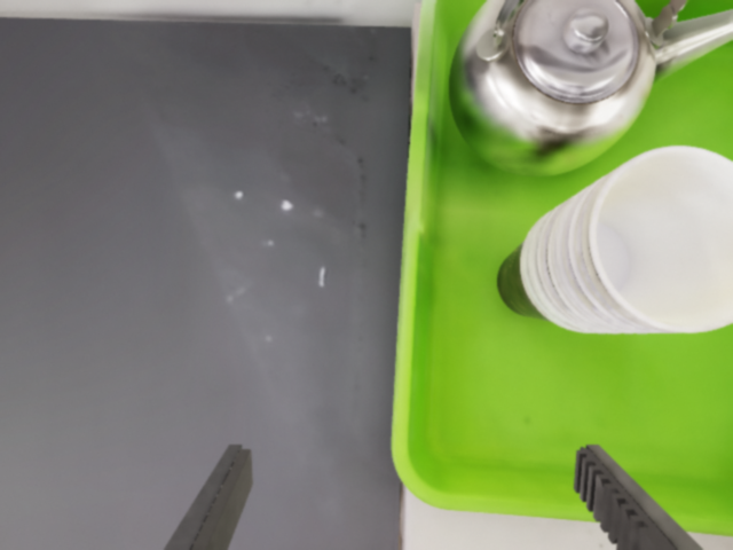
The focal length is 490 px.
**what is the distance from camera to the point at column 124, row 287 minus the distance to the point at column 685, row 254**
13.5 centimeters

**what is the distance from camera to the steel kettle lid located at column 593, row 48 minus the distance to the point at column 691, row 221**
5.2 centimeters

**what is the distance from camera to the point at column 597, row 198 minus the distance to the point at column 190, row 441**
-16.1 centimeters

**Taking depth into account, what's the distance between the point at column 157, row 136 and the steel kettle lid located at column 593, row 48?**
30.8 centimeters

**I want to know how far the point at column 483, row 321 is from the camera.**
35.1 centimeters

